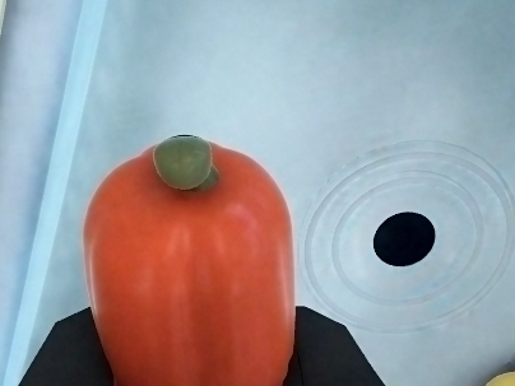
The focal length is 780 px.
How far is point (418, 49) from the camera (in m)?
0.20
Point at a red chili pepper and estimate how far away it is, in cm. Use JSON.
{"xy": [219, 275], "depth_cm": 8.9}
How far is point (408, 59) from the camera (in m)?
0.20
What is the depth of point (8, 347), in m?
0.17
